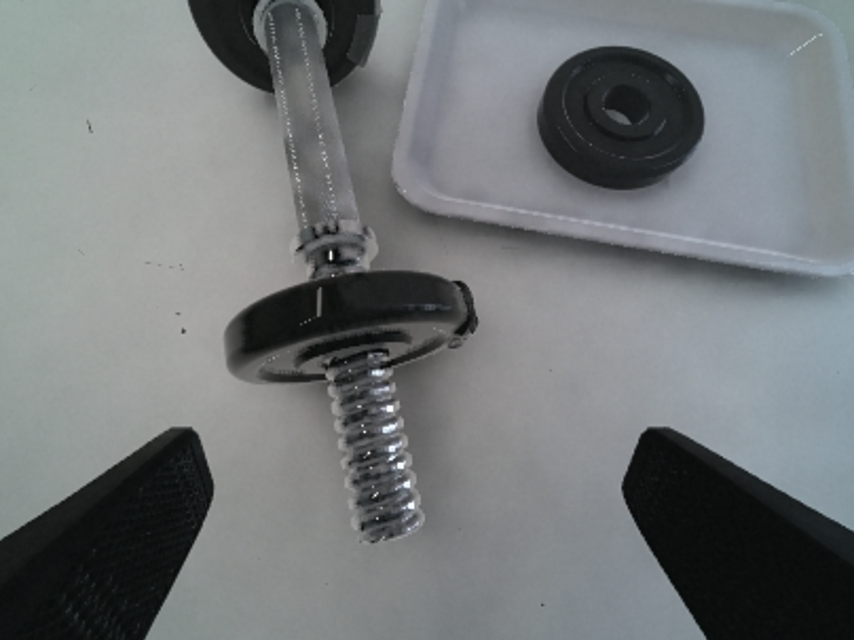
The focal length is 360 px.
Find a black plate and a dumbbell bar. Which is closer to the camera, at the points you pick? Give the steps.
Black plate: pixel (356, 313), depth ≈ 10.1 cm
Dumbbell bar: pixel (335, 222), depth ≈ 14.1 cm
Comparison: 10.1 < 14.1
Closer to the camera: black plate
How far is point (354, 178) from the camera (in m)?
0.22
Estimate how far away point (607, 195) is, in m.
0.22
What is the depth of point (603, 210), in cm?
21.4
